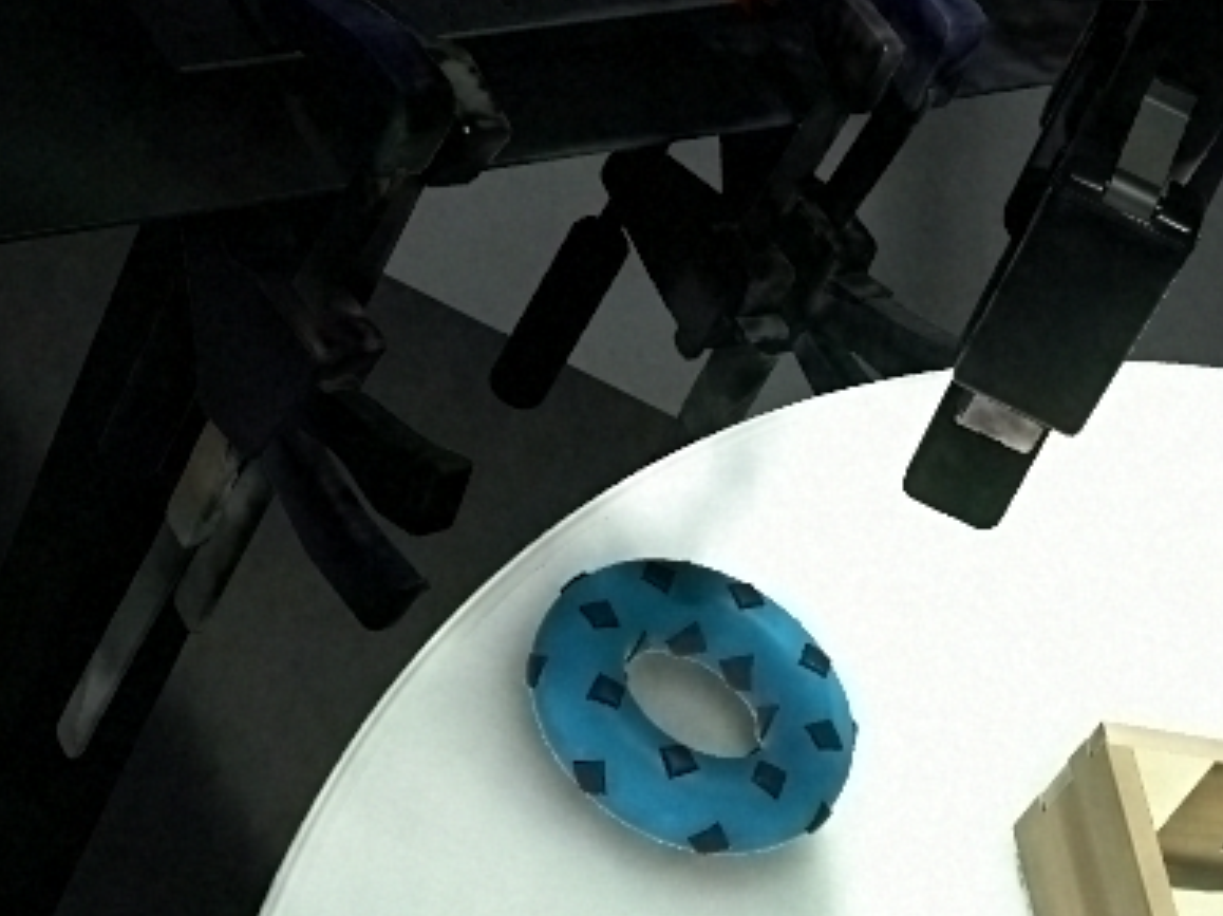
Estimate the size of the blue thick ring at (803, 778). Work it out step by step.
Real size ≈ 9.6 cm
Edge pixels: (535, 635), (848, 777)
Size in the image = √((848 − 535)² + (777 − 635)²) = 344 px
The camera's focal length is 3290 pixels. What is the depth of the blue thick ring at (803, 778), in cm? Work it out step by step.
Depth = focal length × real size / size in the image = 3290 × 9.6 / 344 = 91.8 cm
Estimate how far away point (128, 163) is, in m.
0.99
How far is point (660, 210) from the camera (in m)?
1.19
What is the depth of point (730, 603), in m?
0.93
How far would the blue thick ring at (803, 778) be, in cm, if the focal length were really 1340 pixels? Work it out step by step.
Depth = focal length × real size / size in the image = 1340 × 9.6 / 344 = 37.4 cm
